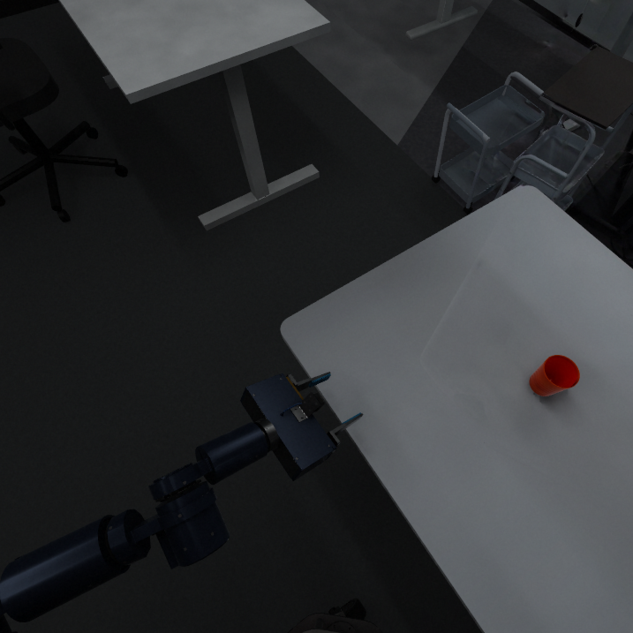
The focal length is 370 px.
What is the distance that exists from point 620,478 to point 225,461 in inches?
28.26

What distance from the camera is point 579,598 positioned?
539 mm

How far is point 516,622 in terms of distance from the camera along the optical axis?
0.531 meters

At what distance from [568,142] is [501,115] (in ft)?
1.076

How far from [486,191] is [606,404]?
139.5cm

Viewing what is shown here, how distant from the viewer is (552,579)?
1.821 feet

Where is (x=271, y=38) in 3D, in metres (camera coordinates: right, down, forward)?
(-0.139, -0.936, 1.391)

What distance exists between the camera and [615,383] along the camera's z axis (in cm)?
71.3

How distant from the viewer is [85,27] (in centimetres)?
146.2

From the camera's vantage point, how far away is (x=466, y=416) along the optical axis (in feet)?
2.309

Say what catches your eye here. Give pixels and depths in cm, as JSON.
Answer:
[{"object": "orange cup", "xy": [553, 381], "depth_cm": 72.0}, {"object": "trolley", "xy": [551, 167], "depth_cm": 140.7}]

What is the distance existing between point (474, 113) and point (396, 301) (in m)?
1.398

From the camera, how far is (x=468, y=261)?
2.912 feet

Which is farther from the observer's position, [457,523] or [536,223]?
[536,223]

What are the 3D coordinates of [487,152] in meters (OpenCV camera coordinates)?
(0.742, -0.685, 1.591)

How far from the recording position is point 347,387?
2.469 feet

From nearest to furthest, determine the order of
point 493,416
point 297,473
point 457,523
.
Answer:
1. point 297,473
2. point 457,523
3. point 493,416

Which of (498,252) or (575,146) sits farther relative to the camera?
(575,146)
